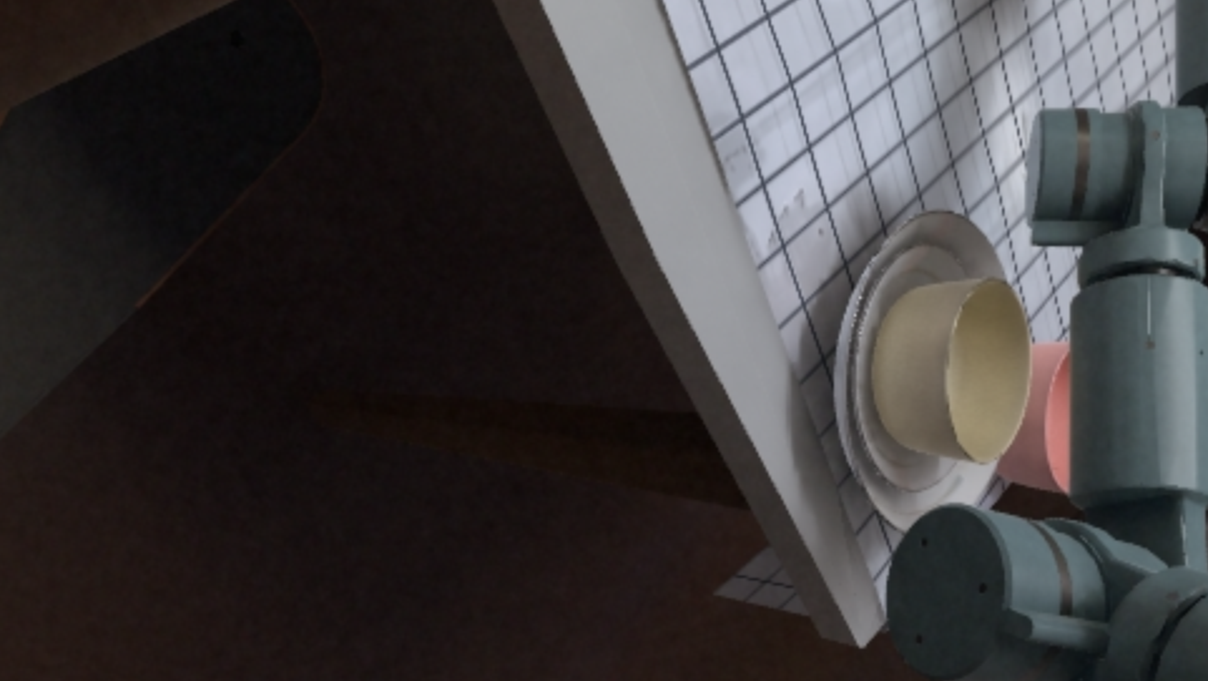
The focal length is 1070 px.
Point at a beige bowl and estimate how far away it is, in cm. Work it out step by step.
Location: (943, 385)
Endpoints: (951, 282), (951, 459)
Size in pixels = 459 - 282 = 177 px
Actual size: about 10.2 cm
Depth = focal length * actual size / size in pixels = 1070 * 10.2 / 177 = 61.7 cm
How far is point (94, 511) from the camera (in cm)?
102.1
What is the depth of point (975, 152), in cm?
73.2
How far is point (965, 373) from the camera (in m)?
0.69
